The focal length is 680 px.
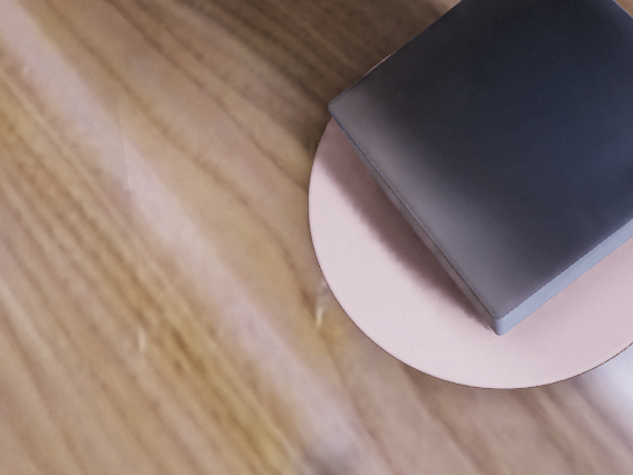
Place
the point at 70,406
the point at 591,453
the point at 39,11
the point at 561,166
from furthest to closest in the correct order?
1. the point at 39,11
2. the point at 70,406
3. the point at 591,453
4. the point at 561,166

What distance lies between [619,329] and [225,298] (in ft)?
0.334

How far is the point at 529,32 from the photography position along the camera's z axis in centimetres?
12.6

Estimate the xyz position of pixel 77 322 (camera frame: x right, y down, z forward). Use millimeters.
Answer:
(-70, 24, 205)

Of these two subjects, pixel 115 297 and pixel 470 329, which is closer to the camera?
pixel 470 329

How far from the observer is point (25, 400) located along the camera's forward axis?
20.4cm

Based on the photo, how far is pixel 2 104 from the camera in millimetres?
228

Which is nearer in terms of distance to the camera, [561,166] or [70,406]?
[561,166]

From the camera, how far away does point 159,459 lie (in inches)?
7.50

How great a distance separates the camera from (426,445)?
173mm

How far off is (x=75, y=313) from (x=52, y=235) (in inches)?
1.03

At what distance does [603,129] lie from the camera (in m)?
0.119

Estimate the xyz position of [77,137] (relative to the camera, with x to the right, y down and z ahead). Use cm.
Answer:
(-7.6, -3.2, 21.8)

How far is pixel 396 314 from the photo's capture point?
0.177 m

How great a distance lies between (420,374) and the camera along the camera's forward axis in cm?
17.7

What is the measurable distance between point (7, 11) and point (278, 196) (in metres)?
0.125

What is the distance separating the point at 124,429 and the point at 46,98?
10.9 cm
